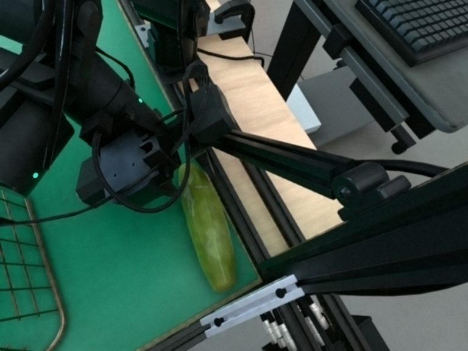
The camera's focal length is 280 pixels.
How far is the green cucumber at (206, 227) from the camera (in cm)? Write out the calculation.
True size ≈ 4.5 cm
Endpoints: (190, 233), (226, 221)
Apparent size = √((226 - 190)² + (233 - 221)²) = 38 px
Depth = focal length × true size / apparent size = 280 × 4.5 / 38 = 33.2 cm
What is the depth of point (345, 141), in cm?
143.3
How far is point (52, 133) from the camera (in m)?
0.170
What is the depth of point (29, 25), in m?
0.146
